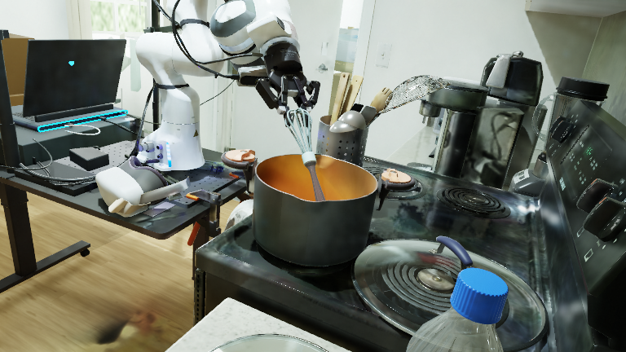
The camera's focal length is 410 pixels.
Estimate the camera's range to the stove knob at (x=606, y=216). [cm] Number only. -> 48
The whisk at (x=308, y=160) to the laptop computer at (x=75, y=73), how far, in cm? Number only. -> 107
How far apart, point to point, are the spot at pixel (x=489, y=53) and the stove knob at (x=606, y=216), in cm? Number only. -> 162
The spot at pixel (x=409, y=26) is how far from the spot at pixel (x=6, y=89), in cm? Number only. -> 167
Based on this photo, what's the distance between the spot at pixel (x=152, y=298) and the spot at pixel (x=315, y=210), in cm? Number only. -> 158
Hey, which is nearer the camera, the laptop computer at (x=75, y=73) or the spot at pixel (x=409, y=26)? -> laptop computer at (x=75, y=73)
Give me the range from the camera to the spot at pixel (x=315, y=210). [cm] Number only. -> 64
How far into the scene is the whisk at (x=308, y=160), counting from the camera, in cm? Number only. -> 76
